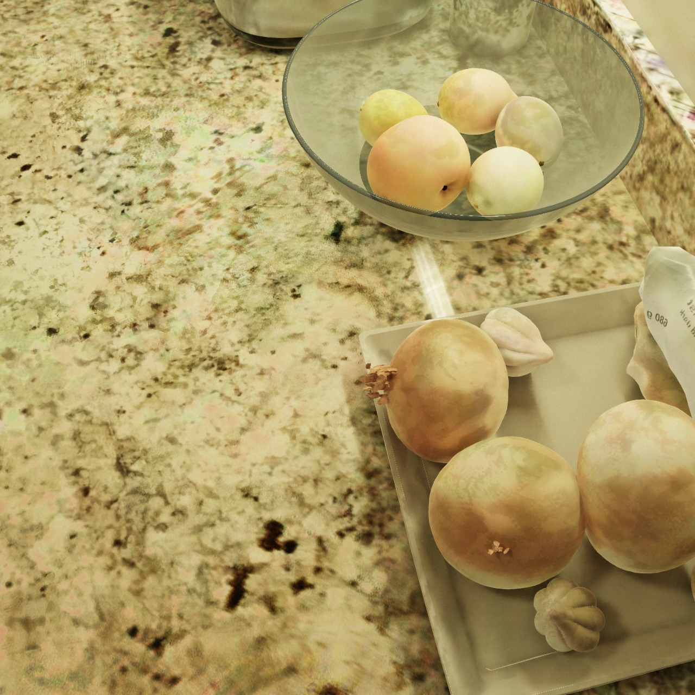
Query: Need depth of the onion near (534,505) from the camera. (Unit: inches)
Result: Approximately 17.3 in
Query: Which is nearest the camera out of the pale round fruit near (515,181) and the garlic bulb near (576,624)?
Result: The garlic bulb
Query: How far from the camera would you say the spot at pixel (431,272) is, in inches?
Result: Approximately 25.8 in
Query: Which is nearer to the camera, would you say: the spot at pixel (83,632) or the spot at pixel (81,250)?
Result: The spot at pixel (83,632)
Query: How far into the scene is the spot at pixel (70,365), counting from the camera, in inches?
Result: Approximately 23.8 in
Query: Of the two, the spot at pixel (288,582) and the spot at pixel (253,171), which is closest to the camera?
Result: The spot at pixel (288,582)
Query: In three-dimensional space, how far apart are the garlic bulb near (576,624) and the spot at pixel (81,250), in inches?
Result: Approximately 19.3 in
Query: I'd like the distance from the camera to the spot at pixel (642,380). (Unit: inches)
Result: Approximately 21.9 in
